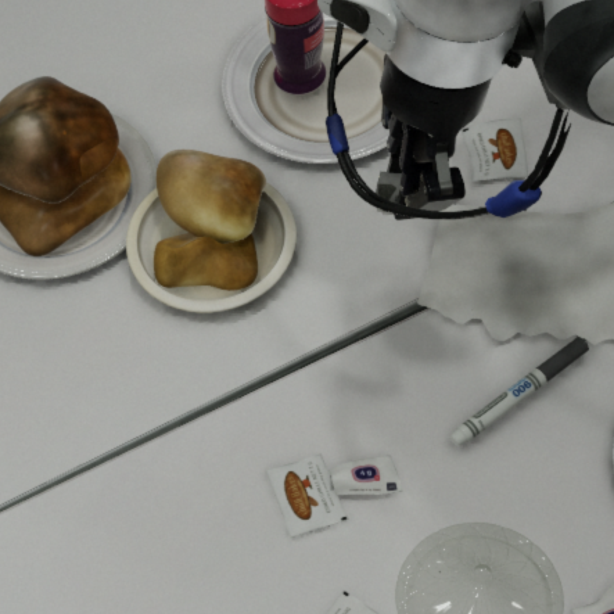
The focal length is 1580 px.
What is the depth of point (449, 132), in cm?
110.2
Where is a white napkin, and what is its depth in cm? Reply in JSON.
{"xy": [567, 279], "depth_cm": 132.1}
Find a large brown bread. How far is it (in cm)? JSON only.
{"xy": [63, 129], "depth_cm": 135.3}
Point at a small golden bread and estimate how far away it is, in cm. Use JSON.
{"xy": [194, 198], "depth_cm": 133.0}
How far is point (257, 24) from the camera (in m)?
1.480
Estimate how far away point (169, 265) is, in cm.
134.7
